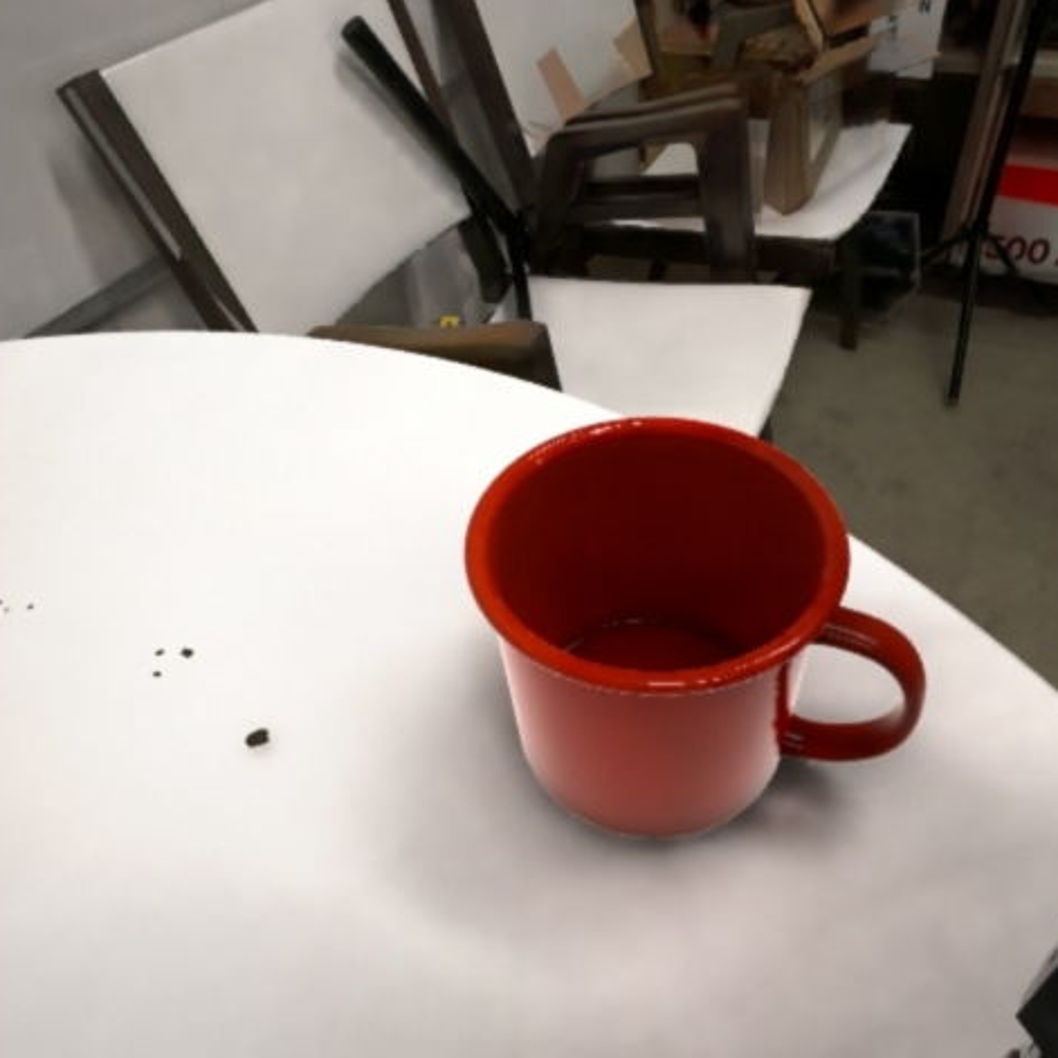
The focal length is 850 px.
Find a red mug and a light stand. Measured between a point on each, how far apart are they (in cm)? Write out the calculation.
Red mug: pixel (591, 609), depth ≈ 28.0 cm
Light stand: pixel (1034, 25), depth ≈ 128.0 cm
Offset across the image ≈ 105.0 cm
Depth offset = 128.0 - 28.0 = 100.0 cm
Distance = √(offset across the image² + depth offset²) = √(105.0² + 100.0²) = 145.0 cm
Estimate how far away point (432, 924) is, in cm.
22.2
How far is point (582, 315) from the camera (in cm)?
108.0
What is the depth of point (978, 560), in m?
1.26
